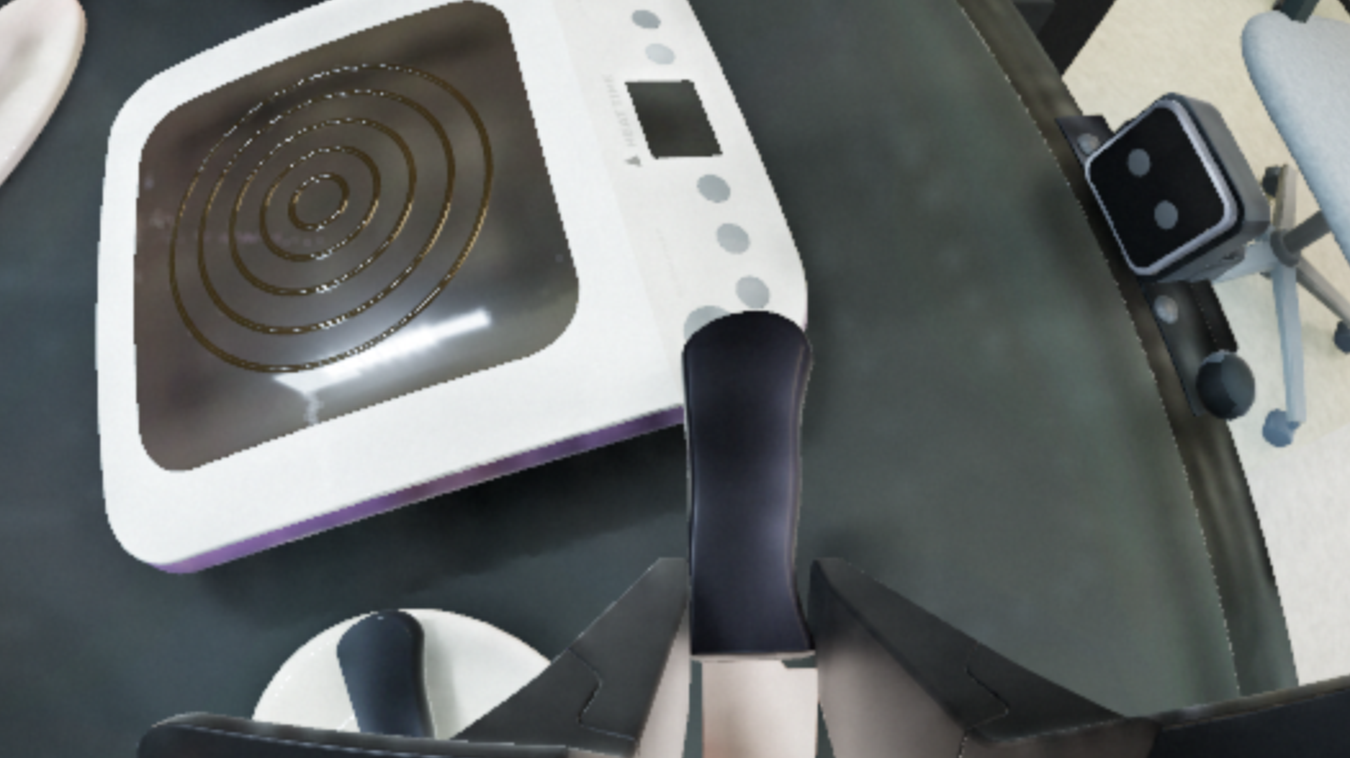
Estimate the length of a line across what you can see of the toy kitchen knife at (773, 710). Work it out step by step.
Physical span ≈ 1.6 cm
Opposite edges: (702, 712), (817, 710)
Span in pixels = √((817 − 702)² + (712 − 710)²) = 115 px
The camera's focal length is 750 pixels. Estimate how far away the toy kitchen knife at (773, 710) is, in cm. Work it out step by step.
Depth = focal length × physical span / span in pixels = 750 × 1.6 / 115 = 10.4 cm
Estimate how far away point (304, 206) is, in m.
0.159
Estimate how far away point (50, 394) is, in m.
0.178
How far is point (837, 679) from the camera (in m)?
0.093
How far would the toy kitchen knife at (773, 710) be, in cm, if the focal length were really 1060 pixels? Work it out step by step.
Depth = focal length × physical span / span in pixels = 1060 × 1.6 / 115 = 14.7 cm
